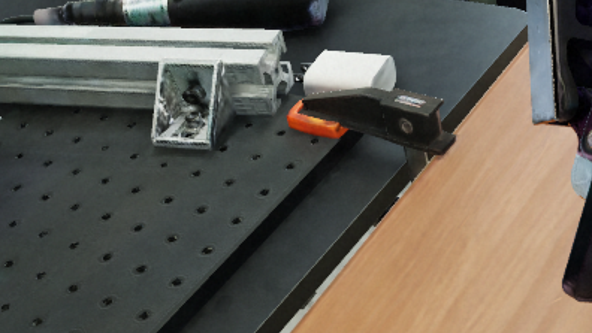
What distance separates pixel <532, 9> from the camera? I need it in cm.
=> 29 centimetres
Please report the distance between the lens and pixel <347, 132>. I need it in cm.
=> 59 centimetres
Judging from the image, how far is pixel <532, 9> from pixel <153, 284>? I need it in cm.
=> 29 centimetres
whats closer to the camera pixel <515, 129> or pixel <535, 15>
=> pixel <535, 15>
